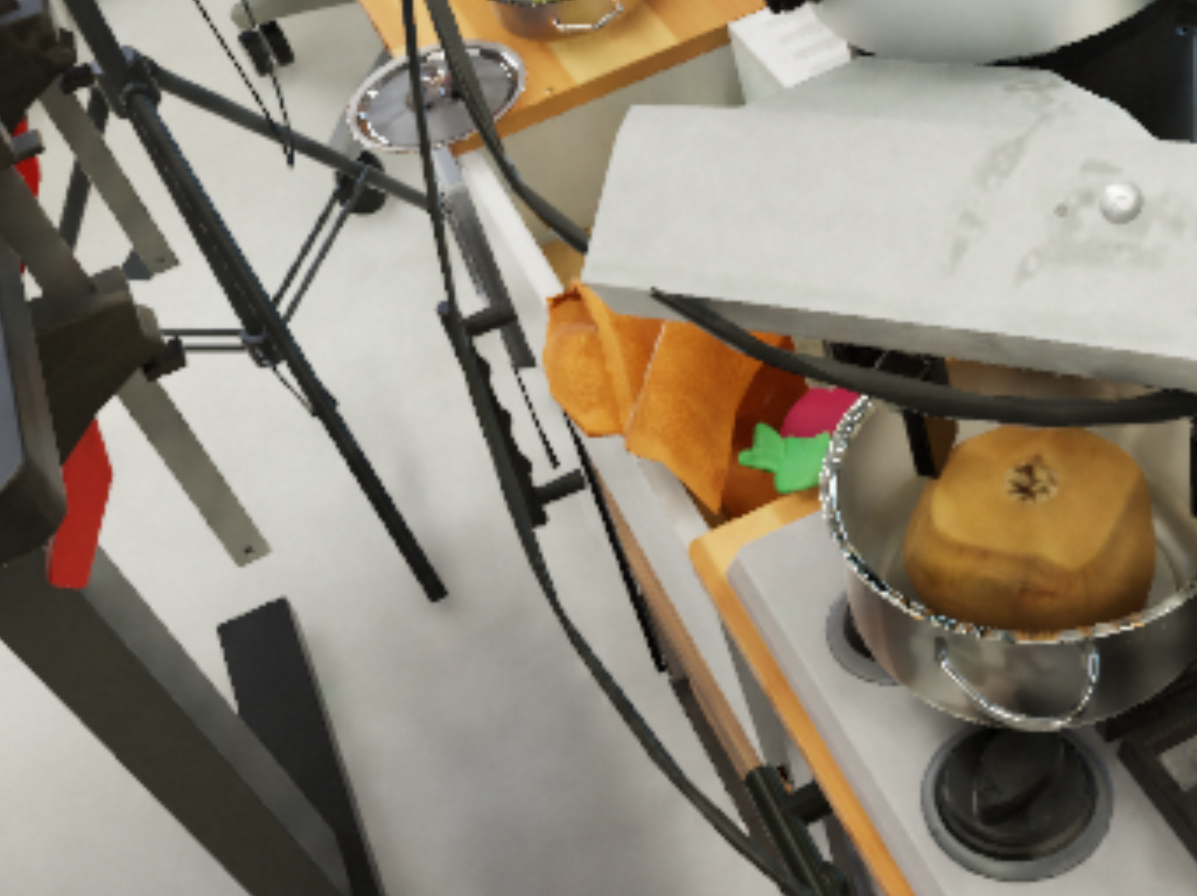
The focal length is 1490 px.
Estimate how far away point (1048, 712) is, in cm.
44.2
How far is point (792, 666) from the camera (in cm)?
52.7
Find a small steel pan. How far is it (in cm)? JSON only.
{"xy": [586, 12], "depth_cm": 80.4}
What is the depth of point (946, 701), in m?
0.453
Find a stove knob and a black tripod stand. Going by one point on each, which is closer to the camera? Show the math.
Stove knob: pixel (985, 806), depth ≈ 44.7 cm
Black tripod stand: pixel (134, 96), depth ≈ 122.8 cm
Compare the depths: 44.7 < 122.8
Closer: stove knob
